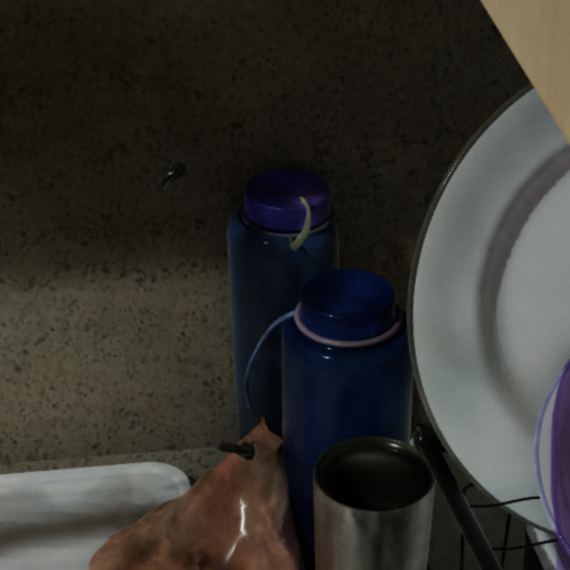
[request] please estimate depth for the point at <15, 345>
[reply] 1.39 m
[request] Do you think the point at <104, 7> or the point at <456, 447> is closer to the camera?
[reply] the point at <456, 447>
[request] So how far away from us is the point at <170, 174> in this picture?
[reply] 0.60 m
[request] What distance is the point at <117, 27> from the camera at?
[reply] 1.26 m
